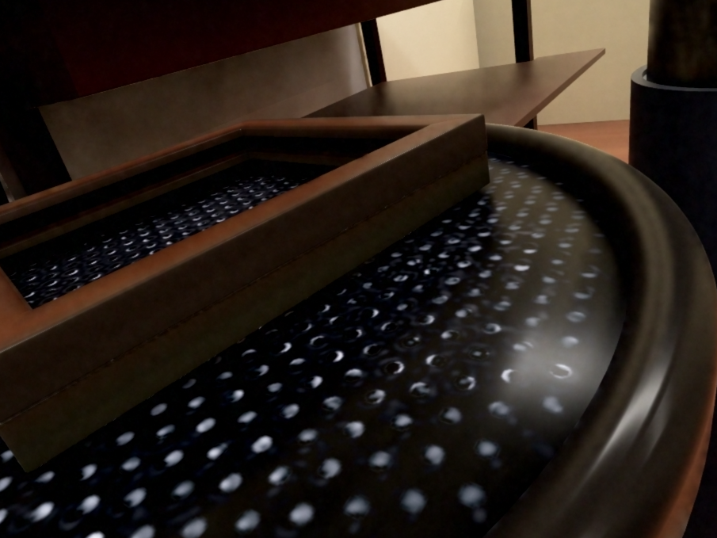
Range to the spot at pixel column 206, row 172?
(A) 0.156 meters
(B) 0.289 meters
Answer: B
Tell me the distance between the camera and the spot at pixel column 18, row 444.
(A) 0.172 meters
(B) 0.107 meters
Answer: B
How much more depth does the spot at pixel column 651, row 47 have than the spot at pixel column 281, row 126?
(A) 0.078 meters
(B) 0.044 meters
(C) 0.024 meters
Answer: A
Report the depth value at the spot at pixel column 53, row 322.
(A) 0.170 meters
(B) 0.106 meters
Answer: B
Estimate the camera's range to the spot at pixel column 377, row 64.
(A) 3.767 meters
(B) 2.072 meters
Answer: B
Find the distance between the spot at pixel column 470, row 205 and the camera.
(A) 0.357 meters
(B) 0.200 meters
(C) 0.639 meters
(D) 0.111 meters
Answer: B
